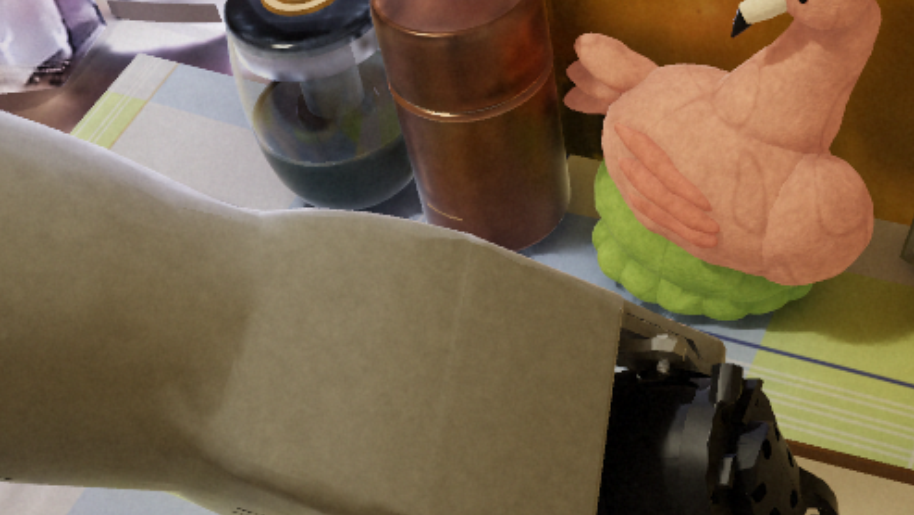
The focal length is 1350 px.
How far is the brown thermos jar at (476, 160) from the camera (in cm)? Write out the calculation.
Physical size: about 10.2 cm
Edges: (412, 173), (564, 144)
Size in pixels = sqrt((564 - 412)^2 + (173 - 144)^2) = 155 px
Distance = focal length * physical size / size in pixels = 1350 * 10.2 / 155 = 88.8 cm
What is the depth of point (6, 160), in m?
0.353
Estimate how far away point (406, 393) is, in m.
0.378
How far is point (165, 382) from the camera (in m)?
0.359
